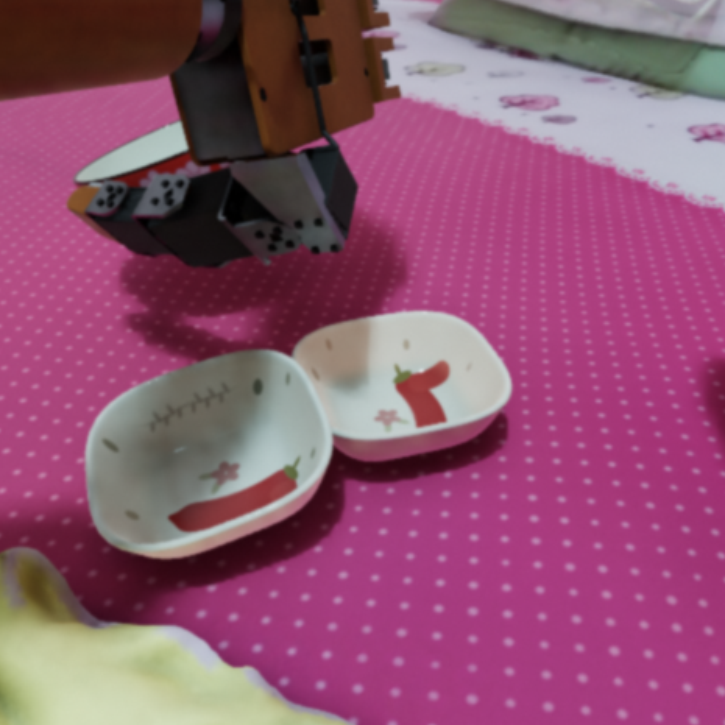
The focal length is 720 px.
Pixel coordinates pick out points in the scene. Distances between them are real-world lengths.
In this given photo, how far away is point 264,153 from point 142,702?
19.9cm

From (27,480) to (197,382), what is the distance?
9.6cm

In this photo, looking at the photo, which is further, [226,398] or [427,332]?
[427,332]

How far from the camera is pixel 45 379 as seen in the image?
425 mm

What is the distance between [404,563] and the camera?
12.25 inches

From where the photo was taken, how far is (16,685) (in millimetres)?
240

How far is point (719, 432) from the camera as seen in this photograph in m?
0.375

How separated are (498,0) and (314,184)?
3.319ft

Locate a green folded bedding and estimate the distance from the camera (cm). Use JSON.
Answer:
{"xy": [538, 39], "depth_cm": 109.3}

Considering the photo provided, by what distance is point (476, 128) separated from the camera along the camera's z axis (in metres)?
0.802

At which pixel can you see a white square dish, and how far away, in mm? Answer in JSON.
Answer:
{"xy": [176, 477], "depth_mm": 344}

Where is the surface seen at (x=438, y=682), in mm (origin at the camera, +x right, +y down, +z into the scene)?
(29, 119, 269)

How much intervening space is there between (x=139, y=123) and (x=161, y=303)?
0.406m

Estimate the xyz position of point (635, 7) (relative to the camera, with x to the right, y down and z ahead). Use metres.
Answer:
(0.366, -0.477, 0.959)

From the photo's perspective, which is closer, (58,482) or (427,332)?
(58,482)

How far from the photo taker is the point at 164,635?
270 mm

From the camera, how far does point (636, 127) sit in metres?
0.817

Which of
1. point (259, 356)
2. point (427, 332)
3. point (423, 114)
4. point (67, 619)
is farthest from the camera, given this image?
point (423, 114)

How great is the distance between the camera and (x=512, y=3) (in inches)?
43.80
